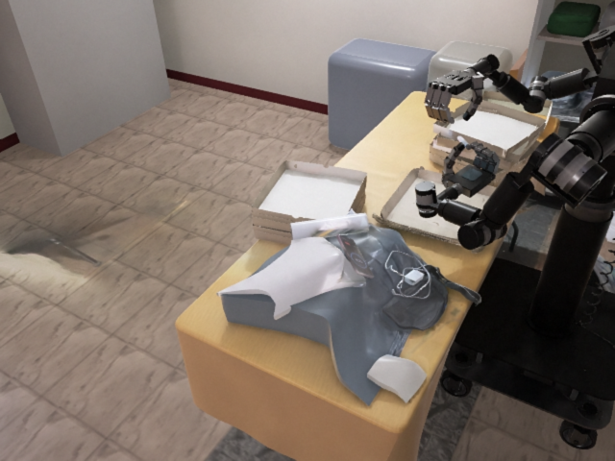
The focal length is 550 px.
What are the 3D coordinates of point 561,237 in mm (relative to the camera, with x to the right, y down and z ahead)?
(864, 24, 1869)

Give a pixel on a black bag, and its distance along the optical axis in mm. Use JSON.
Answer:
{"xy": [419, 312], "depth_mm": 1654}

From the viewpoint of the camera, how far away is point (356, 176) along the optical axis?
2122 millimetres

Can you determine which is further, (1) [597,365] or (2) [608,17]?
(2) [608,17]

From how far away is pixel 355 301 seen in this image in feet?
5.27

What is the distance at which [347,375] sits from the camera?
1.48 m

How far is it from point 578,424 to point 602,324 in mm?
405

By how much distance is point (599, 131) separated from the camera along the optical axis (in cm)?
135.6

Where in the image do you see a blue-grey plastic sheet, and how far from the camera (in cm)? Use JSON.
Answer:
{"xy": [343, 317], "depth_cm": 156.1}

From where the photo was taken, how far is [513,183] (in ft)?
4.72

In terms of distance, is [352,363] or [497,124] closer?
[352,363]

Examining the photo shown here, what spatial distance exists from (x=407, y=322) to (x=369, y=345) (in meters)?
0.15

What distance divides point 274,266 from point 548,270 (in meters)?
1.01

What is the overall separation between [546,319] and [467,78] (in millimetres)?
942

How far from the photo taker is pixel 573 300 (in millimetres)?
1983

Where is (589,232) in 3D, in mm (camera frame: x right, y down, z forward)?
(921, 8, 1795)

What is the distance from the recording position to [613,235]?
3.13 meters

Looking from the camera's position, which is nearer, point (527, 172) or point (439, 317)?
point (527, 172)

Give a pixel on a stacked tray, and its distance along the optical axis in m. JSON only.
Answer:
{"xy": [310, 185], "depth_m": 2.107}

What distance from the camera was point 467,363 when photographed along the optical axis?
2206mm
